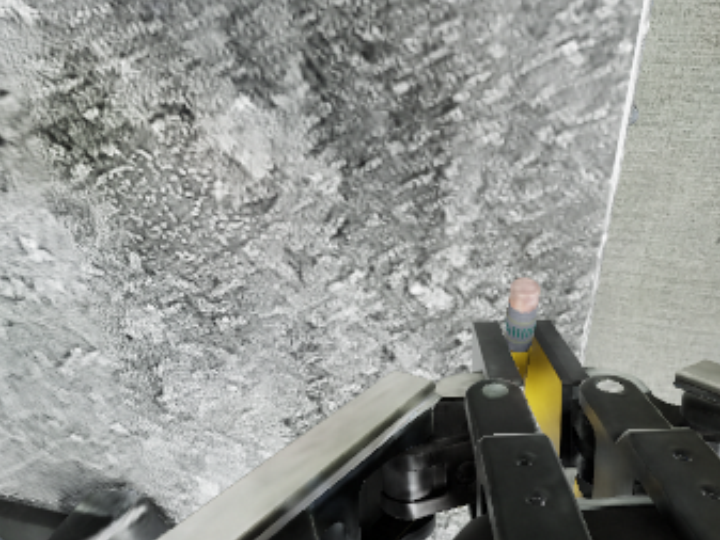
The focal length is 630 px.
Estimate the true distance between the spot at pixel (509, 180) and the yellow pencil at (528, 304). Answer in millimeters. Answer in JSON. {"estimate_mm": 83}
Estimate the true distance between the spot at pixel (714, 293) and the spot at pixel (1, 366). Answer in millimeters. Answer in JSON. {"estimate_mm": 1153}
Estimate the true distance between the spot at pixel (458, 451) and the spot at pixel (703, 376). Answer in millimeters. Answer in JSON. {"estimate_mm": 49}
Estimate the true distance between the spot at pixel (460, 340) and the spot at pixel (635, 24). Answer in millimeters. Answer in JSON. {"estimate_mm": 134}
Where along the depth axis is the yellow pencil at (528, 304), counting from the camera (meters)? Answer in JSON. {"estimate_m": 0.143}
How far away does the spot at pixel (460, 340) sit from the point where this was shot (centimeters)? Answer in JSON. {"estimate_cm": 25.8}
